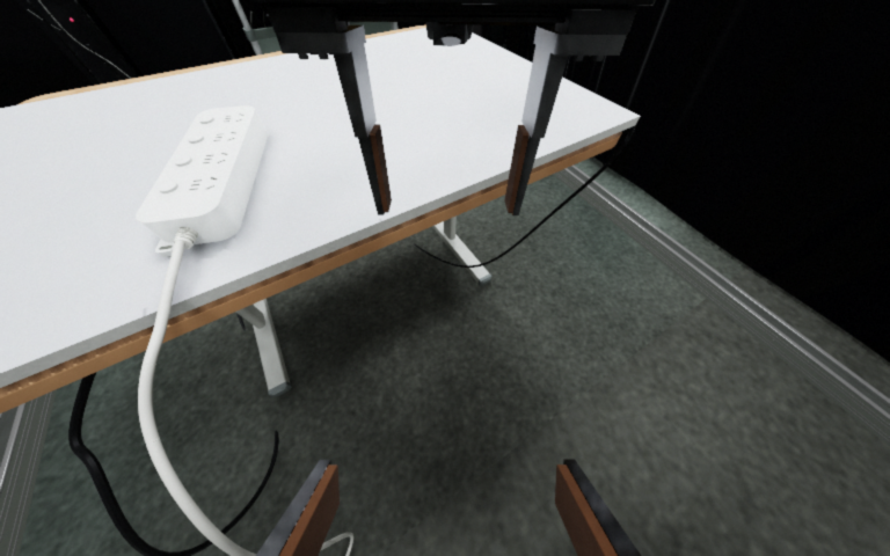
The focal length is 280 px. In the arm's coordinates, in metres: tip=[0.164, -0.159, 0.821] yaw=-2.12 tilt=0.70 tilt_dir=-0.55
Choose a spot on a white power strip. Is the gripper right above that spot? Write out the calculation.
White power strip: at (204, 162)
Going straight down, the gripper lands at: (445, 468)
Error right in the picture ~ -0.244 m
Error up in the picture ~ 0.260 m
Picture right, in the arm's axes = (cos(yaw), sin(yaw)) = (cos(-2.12), sin(-2.12)) = (-0.522, -0.853)
Picture up, in the arm's axes = (-sin(yaw), cos(yaw)) = (0.853, -0.522)
Move = error right * picture right + error up * picture up = -0.244 * (-0.522, -0.853) + 0.260 * (0.853, -0.522) = (0.349, 0.072) m
Goal = tip + move = (0.164, -0.159) + (0.349, 0.072) = (0.513, -0.087) m
Length of the move = sqrt(0.349**2 + 0.072**2) = 0.356 m
Lined up (within 0.02 m)? 0.356 >= 0.02, so no
